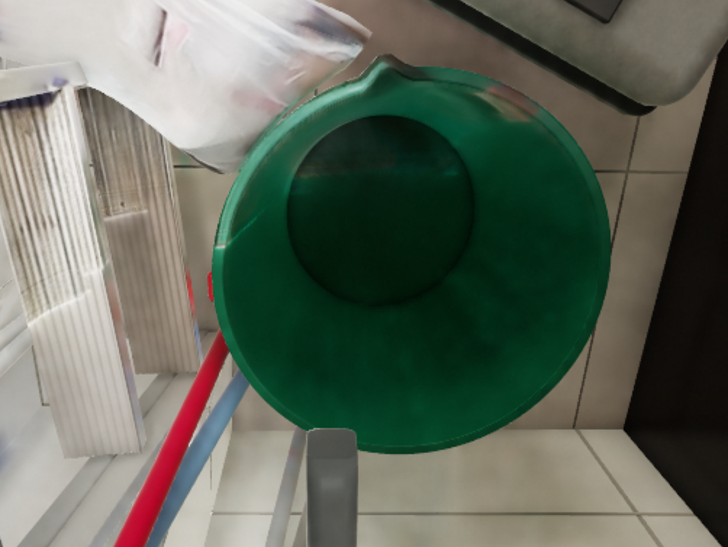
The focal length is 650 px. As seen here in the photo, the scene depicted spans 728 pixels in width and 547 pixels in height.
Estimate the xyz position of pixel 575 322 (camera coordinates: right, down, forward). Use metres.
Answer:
(0.217, 0.057, 0.696)

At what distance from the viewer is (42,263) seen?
0.551 metres

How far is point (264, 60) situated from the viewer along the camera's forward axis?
1.918 ft

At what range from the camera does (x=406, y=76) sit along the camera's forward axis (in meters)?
0.604

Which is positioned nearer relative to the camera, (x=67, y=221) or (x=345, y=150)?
(x=67, y=221)

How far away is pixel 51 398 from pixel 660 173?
0.874m

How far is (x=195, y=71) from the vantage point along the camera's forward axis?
0.564 metres

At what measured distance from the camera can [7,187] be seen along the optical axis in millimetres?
531

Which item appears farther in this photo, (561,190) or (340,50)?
(561,190)

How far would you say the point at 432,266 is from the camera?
1018 millimetres

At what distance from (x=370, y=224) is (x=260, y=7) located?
1.510 feet

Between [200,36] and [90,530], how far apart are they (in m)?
0.413

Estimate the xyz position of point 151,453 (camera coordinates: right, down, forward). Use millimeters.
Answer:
(-217, 184, 623)

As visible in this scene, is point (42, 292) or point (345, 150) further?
point (345, 150)

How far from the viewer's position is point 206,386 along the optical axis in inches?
26.01

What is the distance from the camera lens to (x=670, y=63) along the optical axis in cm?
77.9

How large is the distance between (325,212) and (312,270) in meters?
0.090

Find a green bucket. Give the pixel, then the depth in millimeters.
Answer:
(392,215), 993 millimeters
